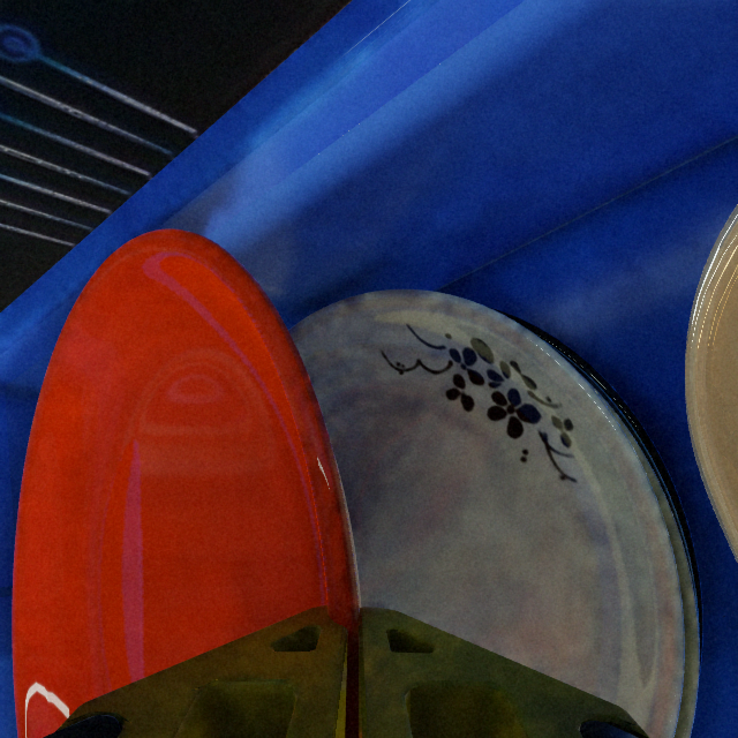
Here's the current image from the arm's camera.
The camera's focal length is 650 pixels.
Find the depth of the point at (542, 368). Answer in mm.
146 millimetres.
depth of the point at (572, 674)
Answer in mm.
149 millimetres.
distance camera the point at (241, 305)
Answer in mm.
104 millimetres.
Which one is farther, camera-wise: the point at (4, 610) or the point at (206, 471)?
The point at (4, 610).
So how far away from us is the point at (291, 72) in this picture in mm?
120 millimetres.
